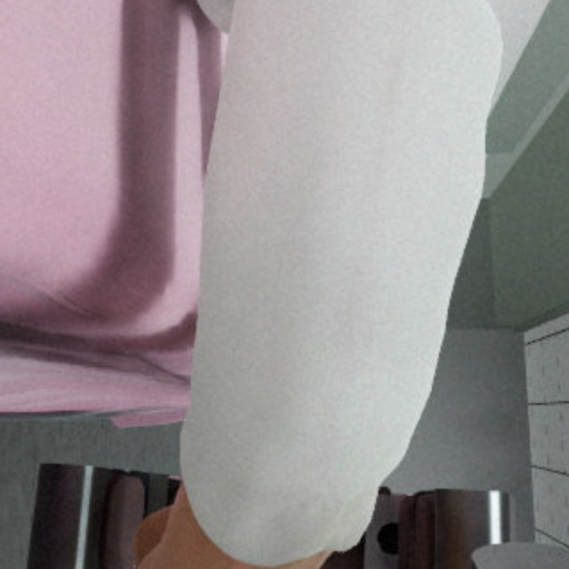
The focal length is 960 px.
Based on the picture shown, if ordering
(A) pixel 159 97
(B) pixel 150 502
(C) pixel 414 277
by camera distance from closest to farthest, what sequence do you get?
1. (C) pixel 414 277
2. (A) pixel 159 97
3. (B) pixel 150 502

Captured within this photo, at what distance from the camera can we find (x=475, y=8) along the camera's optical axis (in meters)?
0.165

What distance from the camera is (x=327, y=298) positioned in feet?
0.516

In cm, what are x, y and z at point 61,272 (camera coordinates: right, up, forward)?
(-3.9, 0.2, 16.7)

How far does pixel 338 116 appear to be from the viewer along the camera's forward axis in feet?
0.494

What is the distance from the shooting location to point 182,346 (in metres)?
0.315

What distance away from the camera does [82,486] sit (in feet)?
0.950

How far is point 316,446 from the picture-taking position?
16.9cm

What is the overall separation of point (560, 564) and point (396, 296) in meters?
0.070

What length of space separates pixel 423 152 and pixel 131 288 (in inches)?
2.99

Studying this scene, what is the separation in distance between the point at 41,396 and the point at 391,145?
4.146ft

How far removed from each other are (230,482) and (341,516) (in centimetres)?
2.6

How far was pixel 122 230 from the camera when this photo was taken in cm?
17.6

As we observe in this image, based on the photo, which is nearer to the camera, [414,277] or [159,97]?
[414,277]

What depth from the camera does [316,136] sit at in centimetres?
15.1

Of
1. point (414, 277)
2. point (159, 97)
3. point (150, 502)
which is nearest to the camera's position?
point (414, 277)

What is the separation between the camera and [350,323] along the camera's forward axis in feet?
0.522

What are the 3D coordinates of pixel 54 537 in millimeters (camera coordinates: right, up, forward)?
(-67, -73, 285)

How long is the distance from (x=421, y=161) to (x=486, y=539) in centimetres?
15.1

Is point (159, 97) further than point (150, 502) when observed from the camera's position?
No

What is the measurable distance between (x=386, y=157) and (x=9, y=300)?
0.262 feet

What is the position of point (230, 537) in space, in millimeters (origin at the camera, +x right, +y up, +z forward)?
(-10, -46, 181)
